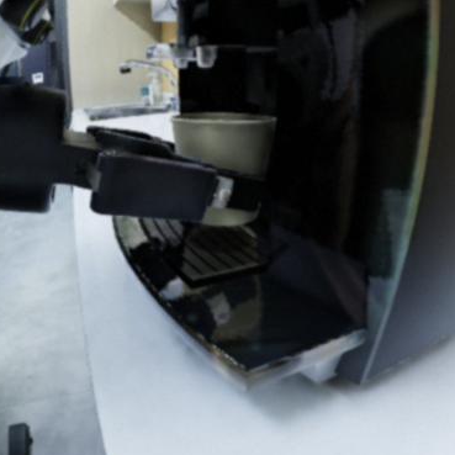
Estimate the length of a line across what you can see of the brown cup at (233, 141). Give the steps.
Physical size ≈ 6.2 cm
Endpoints: (172, 129), (271, 149)
Size in pixels = √((271 − 172)² + (149 − 129)²) = 101 px
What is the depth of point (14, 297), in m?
1.71
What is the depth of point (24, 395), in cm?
117.0
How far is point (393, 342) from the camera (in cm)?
16.8
